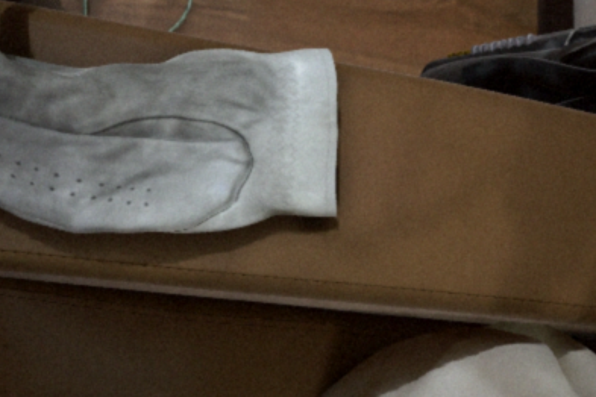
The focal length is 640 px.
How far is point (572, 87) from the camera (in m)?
0.529
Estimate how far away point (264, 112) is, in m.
0.249
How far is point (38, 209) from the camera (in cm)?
21.4
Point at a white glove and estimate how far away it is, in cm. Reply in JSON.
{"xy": [90, 155], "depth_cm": 21.2}
